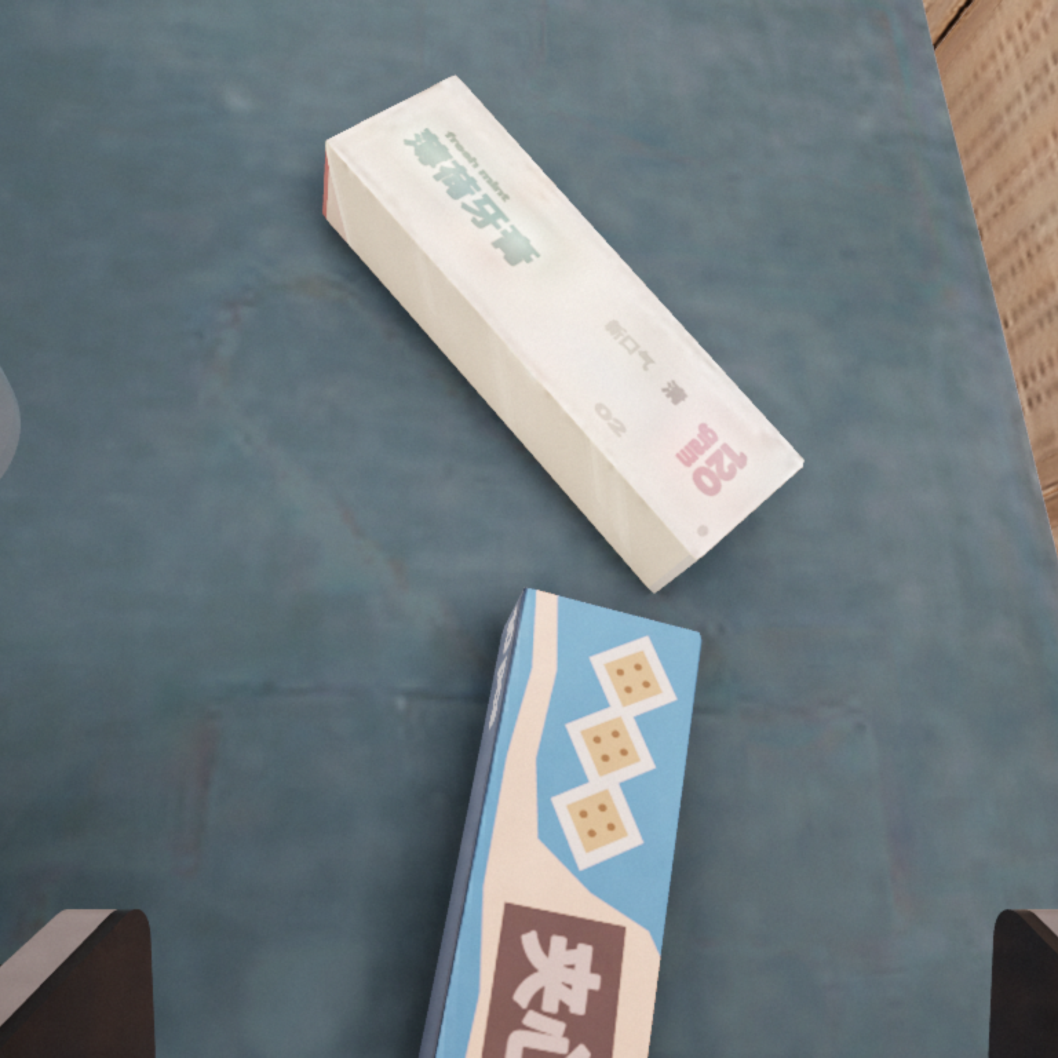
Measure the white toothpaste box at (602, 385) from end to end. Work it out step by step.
Real size ≈ 18.6 cm
Edges: (365, 120), (731, 530)
Apparent size = √((731 - 365)² + (530 - 120)²) = 550 px
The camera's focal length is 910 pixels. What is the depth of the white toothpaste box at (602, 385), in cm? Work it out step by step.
Distance = focal length · real size / apparent size = 910 · 18.6 / 550 = 30.8 cm
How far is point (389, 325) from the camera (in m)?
0.33
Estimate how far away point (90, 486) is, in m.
0.29
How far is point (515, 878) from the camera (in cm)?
24.0
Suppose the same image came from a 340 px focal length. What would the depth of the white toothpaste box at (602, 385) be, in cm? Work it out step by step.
Distance = focal length · real size / apparent size = 340 · 18.6 / 550 = 11.5 cm
